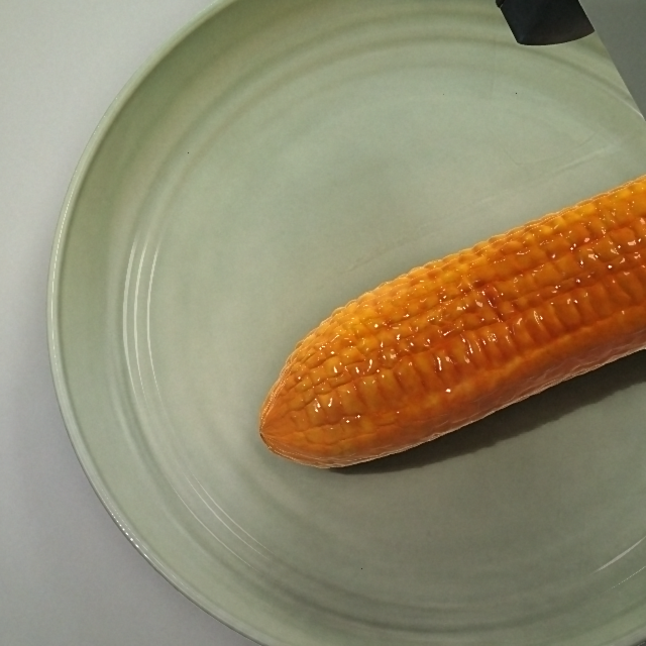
- So how far away from us is the surface at (486, 235) in this picture?
A: 39.0 cm B: 13.2 cm C: 7.7 cm D: 22.7 cm
- A
- Is distance camera to the surface at (534, 522) smaller than 76 cm?
A: Yes B: No
- A
- What is the Euclidean distance between the surface at (453, 357) and the surface at (206, 245)?
A: 5.3 cm B: 3.3 cm C: 8.6 cm D: 2.0 cm
- C
- Under 60 cm from the camera, the corn at (477, 307)?
A: Yes B: No
- A
- Distance of the surface at (206, 245) from the lens?
A: 27.5 cm B: 39.7 cm
- B
- Guess how far the surface at (453, 357) is from the lens.
A: 34.4 cm B: 20.4 cm C: 58.0 cm
- A
- Depth reading at the surface at (94, 327)?
A: 103.4 cm B: 38.2 cm C: 62.8 cm D: 170.3 cm
- B
